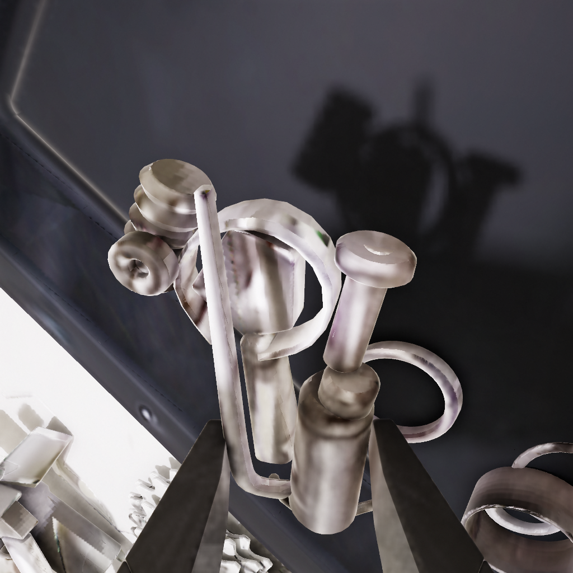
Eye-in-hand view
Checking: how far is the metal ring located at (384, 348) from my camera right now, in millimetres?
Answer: It's 169 millimetres away.
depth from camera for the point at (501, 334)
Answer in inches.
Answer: 6.1 inches, roughly.
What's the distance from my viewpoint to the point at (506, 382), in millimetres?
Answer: 162 millimetres or so.
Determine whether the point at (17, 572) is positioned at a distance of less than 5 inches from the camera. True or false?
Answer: false
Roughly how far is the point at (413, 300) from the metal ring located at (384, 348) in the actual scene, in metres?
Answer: Best guess: 0.017 metres.
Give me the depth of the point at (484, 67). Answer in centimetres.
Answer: Estimated at 12.7 centimetres.
